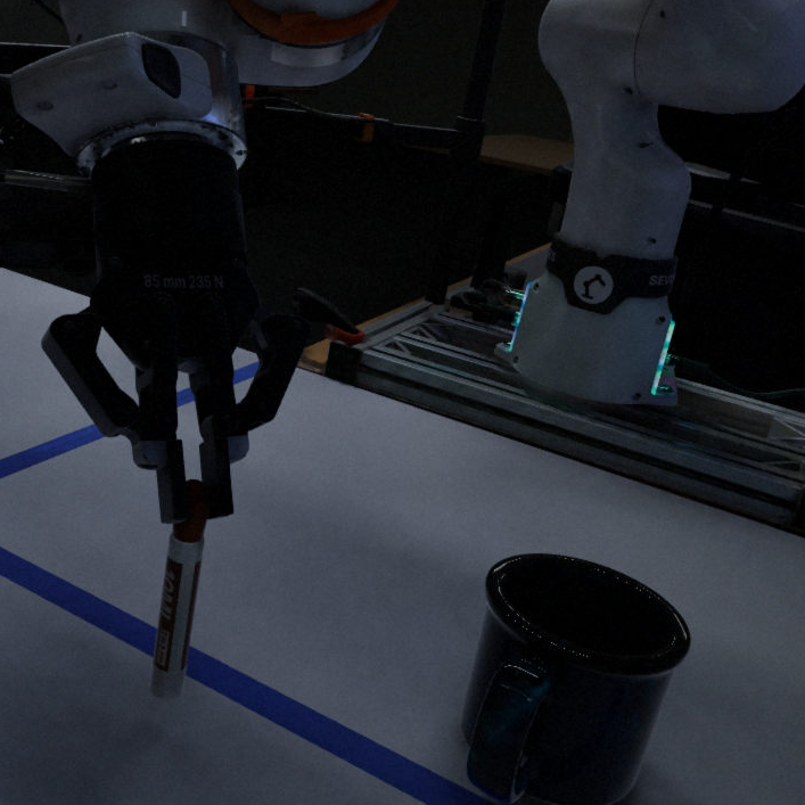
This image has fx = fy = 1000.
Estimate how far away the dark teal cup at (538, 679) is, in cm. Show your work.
True span ≈ 9.6 cm
Endpoints: (471, 668), (663, 702)
Span in pixels = sqrt((663 - 471)^2 + (702 - 668)^2) = 195 px
Distance from the camera = focal length * true span / span in pixels = 1000 * 9.6 / 195 = 49.2 cm
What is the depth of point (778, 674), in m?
0.657
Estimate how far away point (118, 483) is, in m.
0.777
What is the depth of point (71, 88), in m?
0.435
